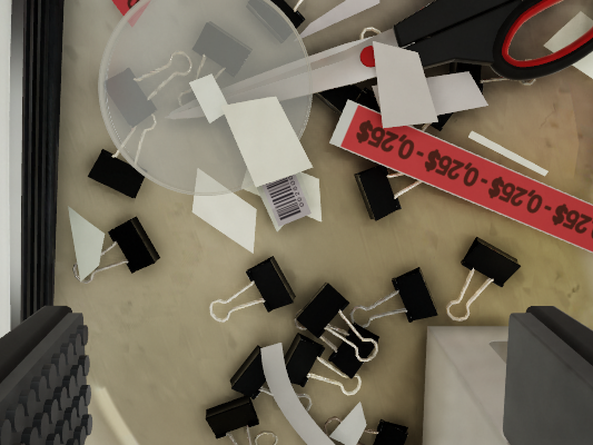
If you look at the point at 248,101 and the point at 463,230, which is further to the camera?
the point at 463,230

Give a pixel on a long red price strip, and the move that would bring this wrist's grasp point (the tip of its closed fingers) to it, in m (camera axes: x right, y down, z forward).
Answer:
[423,155], offset (0.063, -0.056, 0.240)

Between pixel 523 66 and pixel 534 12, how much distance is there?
26mm

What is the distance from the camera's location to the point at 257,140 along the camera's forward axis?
344 millimetres

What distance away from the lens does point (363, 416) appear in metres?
0.392

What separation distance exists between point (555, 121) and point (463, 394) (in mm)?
150

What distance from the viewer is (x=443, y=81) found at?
35.3cm

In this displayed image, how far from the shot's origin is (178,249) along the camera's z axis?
1.236 ft

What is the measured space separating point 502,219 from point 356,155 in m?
0.084

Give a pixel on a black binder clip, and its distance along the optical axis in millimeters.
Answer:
[500, 265], 375 millimeters

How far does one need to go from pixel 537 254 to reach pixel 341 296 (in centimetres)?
10.6

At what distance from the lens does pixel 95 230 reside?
0.371 metres

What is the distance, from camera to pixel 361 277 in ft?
1.255

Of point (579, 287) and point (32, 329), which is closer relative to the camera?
point (32, 329)

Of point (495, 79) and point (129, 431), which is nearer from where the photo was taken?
point (495, 79)

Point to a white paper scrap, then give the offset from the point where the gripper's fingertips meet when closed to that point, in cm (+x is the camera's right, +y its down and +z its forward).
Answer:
(282, 152), offset (-0.7, -5.5, 22.1)

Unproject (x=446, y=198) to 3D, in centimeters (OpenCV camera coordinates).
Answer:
(7.8, -1.2, 37.6)

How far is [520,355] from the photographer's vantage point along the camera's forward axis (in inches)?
4.21

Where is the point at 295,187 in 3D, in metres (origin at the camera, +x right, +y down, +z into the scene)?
(-0.001, -0.018, 0.366)

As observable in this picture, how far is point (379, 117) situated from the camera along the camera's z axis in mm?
355
